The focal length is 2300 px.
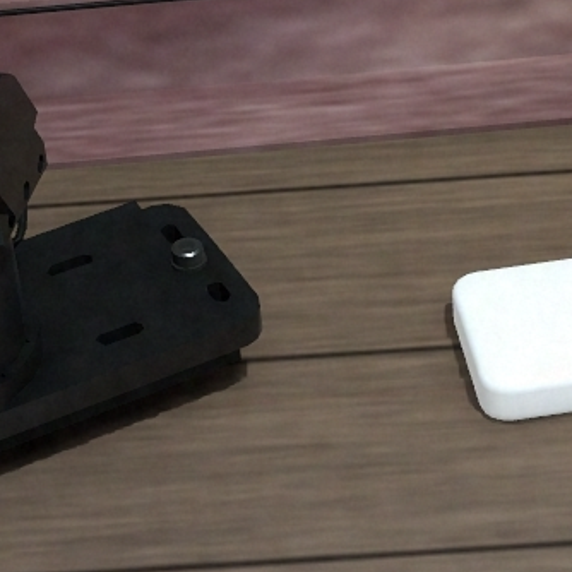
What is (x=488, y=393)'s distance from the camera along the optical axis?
2.338 feet

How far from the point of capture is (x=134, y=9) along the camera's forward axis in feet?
2.819

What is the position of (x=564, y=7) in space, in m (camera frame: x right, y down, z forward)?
(0.104, -0.104, 0.862)

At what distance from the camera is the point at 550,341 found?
72.2 centimetres

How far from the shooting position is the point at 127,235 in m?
0.748

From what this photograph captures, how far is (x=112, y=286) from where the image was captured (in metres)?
0.728

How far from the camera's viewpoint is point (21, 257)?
0.743 metres

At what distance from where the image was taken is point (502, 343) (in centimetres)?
72.3

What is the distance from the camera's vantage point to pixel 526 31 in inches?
33.98

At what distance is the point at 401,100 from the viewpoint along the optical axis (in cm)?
85.2
